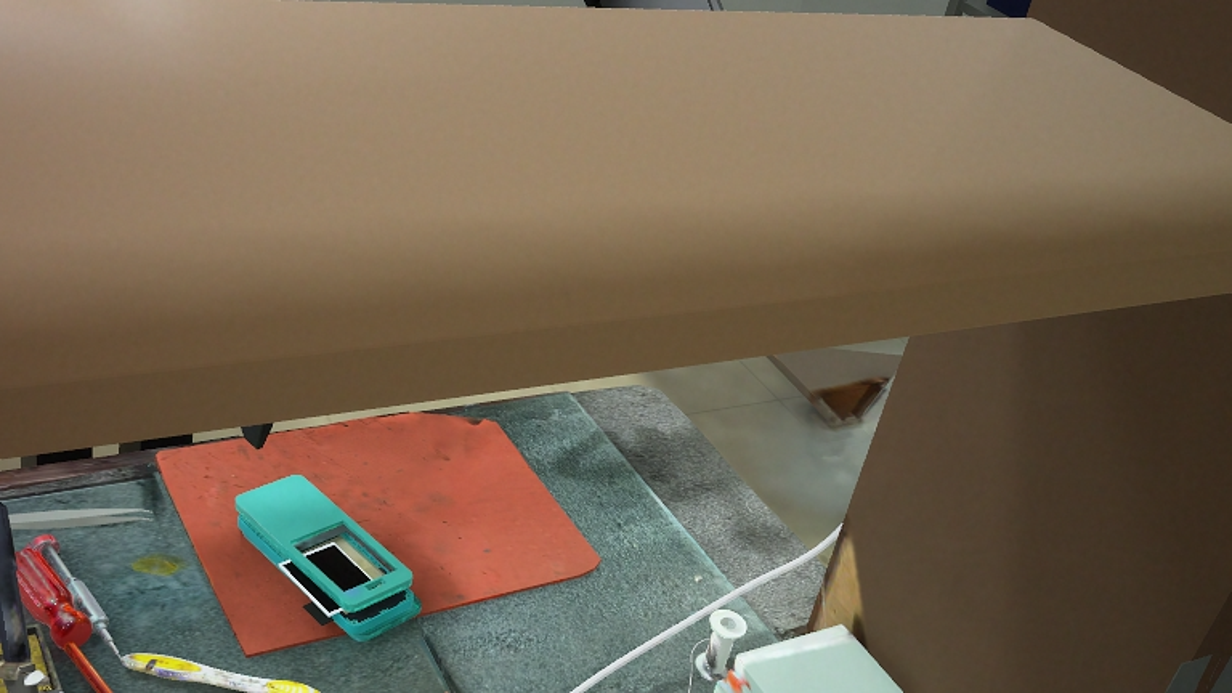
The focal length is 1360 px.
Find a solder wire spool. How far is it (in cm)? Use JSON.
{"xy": [709, 668], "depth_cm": 85.4}
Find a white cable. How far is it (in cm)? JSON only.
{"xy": [737, 592], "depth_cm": 86.0}
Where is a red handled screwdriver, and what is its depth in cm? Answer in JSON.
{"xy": [32, 589], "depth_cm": 77.7}
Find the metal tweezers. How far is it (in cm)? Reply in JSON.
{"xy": [66, 520], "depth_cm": 85.6}
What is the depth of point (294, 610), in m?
0.83
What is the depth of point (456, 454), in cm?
99.2
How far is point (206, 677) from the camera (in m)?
0.76
